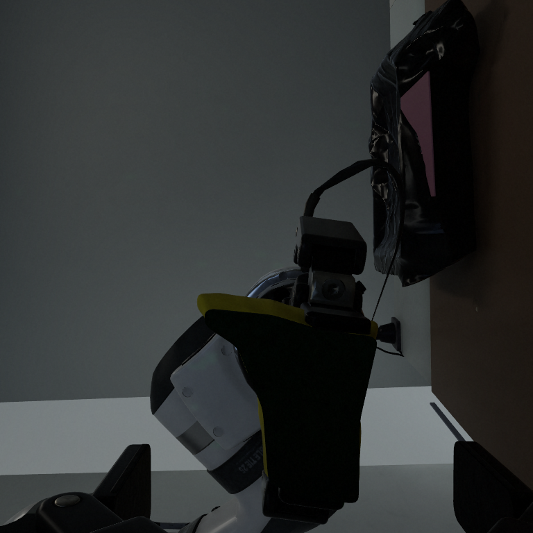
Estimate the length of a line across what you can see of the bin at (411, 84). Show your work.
Real span ≈ 35.5 cm
Opposite edges: (421, 281), (425, 13)
Span in the image = √((425 - 421)² + (281 - 13)²) = 268 px
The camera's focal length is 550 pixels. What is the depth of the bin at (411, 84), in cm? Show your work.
Depth = focal length × real span / span in the image = 550 × 35.5 / 268 = 72.9 cm
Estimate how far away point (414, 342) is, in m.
1.150
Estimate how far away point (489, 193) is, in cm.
71.5
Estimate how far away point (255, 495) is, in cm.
41.8
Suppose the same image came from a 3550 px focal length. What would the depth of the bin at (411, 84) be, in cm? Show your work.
Depth = focal length × real span / span in the image = 3550 × 35.5 / 268 = 470.2 cm
